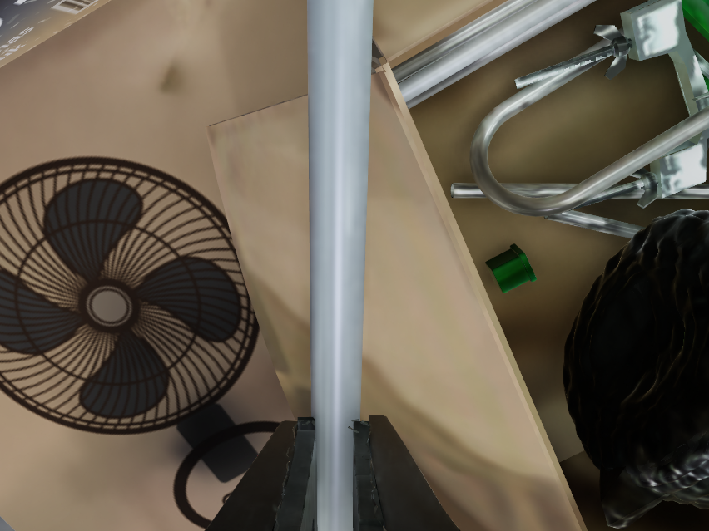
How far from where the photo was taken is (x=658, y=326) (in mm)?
247

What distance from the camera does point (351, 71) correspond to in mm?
73

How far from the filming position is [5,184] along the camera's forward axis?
0.261m

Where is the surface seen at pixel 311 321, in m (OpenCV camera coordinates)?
(-0.006, 0.008, 0.088)

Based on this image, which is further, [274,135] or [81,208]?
[81,208]

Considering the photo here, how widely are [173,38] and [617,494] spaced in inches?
9.19

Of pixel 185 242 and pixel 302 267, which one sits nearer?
pixel 302 267

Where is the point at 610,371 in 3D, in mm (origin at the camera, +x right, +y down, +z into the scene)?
(101, 42, 258)

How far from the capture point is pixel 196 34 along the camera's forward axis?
249mm

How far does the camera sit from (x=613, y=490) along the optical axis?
0.231 m

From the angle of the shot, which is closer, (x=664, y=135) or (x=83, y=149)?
(x=664, y=135)

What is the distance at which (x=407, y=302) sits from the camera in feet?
0.528

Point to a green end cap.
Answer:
(502, 267)

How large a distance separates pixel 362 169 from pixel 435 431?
0.122 m

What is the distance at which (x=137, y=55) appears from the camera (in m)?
0.250

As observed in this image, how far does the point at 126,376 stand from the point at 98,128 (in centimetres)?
11.0

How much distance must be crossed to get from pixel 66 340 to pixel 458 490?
185 mm

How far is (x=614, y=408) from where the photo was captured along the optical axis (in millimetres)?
244
